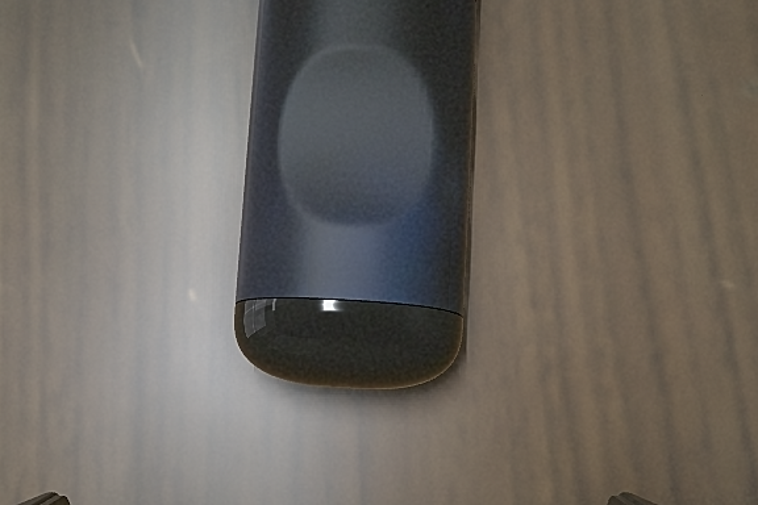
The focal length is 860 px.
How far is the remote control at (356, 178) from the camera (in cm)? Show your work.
True size ~ 4.0 cm
Edge pixels: (244, 172), (469, 184)
Size in the image = sqrt((469 - 244)**2 + (184 - 172)**2) = 225 px
Depth = focal length * true size / size in the image = 860 * 4.0 / 225 = 15.3 cm
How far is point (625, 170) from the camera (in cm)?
17.0
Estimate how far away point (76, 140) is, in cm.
17.3
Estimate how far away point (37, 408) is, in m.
0.164
